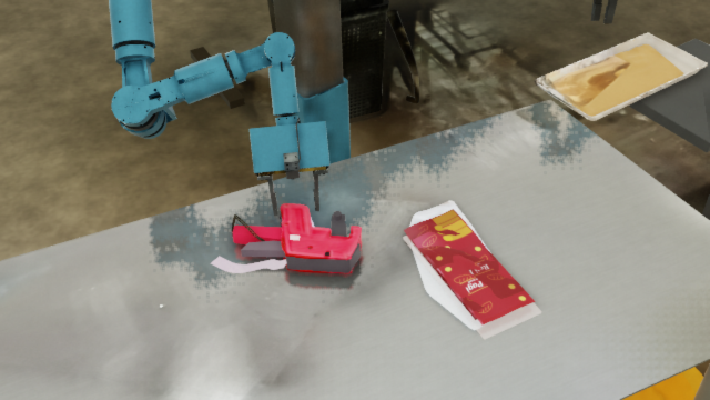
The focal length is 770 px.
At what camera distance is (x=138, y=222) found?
4.911ft

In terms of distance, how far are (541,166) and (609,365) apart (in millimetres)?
506

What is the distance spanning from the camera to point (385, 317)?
1.30 meters

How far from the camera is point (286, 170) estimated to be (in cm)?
139.0

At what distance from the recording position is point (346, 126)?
81.32 inches

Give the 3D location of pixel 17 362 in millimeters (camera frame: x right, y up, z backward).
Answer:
(-550, -264, -1248)

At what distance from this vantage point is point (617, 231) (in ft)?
4.73

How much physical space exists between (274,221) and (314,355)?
33.4cm

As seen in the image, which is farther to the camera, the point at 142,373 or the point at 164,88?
the point at 164,88

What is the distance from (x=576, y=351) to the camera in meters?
1.24

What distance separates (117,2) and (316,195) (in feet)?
1.78

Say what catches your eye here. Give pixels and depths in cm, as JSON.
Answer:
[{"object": "white sheet", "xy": [446, 301], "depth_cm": 131.9}, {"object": "shallow rectangular tray", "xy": [686, 61], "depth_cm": 191.4}]

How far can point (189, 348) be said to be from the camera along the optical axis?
1.26 m

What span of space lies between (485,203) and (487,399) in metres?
0.45

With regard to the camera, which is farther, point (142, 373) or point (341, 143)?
point (341, 143)

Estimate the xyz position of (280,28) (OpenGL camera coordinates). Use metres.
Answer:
(-0.184, 0.422, -1.889)

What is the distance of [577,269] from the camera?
1.37 metres

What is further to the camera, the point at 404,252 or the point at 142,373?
the point at 404,252
